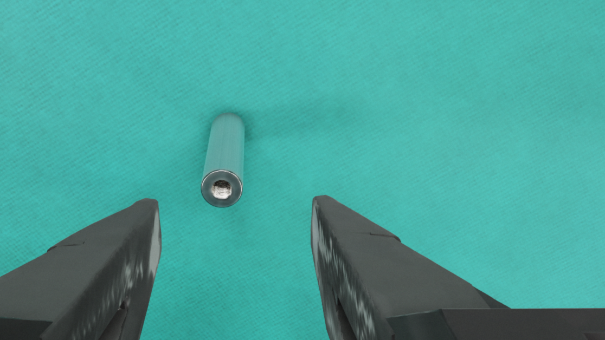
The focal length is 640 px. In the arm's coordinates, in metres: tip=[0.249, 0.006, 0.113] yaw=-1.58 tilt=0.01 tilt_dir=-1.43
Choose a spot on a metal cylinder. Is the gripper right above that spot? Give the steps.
Metal cylinder: pixel (227, 138)
Going straight down, the gripper lands at: (242, 100)
Gap right in the image ≈ -0.005 m
Gap up in the image ≈ -0.004 m
Image right, in the arm's axes = (cos(yaw), sin(yaw)) = (cos(-1.58), sin(-1.58)) = (-0.009, -1.000)
Image up, in the arm's axes = (-sin(yaw), cos(yaw)) = (1.000, -0.009)
Move = gap right × image right + gap up × image up = -0.005 × (-0.009, -1.000) + (-0.004) × (1.000, -0.009) = (-0.004, 0.005) m
Target = tip + move = (0.249, 0.006) + (-0.004, 0.005) = (0.245, 0.011) m
Length of the move = √((-0.004)² + 0.005²) = 0.006 m
Lined up (within 0.02 m)? 0.006 < 0.02, so yes
